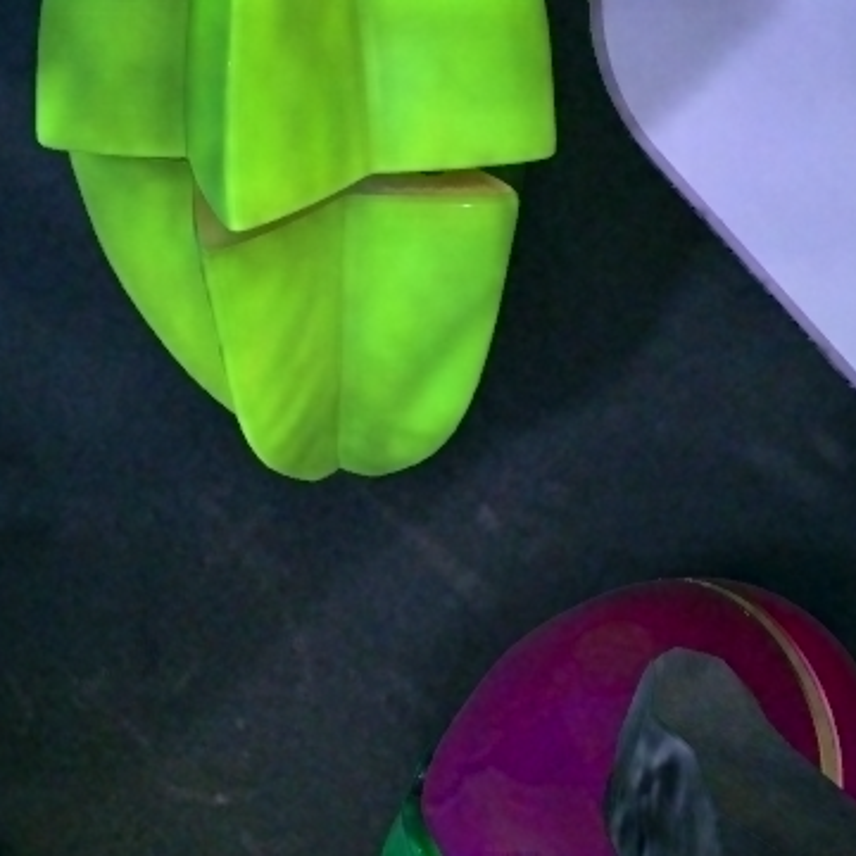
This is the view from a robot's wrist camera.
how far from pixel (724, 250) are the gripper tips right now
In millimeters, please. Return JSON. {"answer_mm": 82}
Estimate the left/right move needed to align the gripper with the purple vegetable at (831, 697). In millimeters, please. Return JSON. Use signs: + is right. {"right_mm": 55}
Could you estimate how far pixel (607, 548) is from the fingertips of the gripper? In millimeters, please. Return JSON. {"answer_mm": 89}
